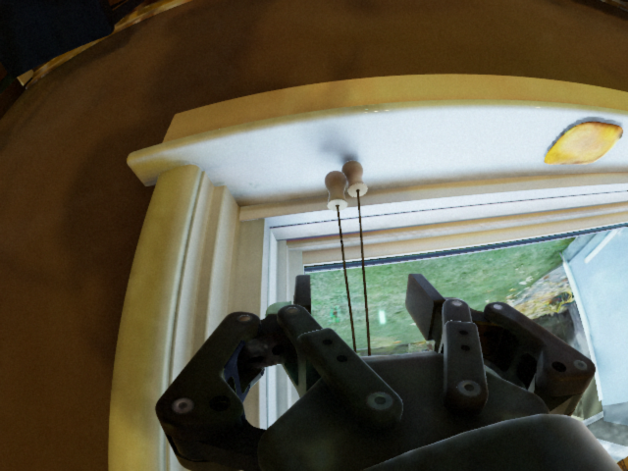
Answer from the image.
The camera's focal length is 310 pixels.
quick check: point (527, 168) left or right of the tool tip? right
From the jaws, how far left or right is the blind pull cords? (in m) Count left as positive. +0.003
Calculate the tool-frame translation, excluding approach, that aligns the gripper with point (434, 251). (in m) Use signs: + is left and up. -0.109, -0.027
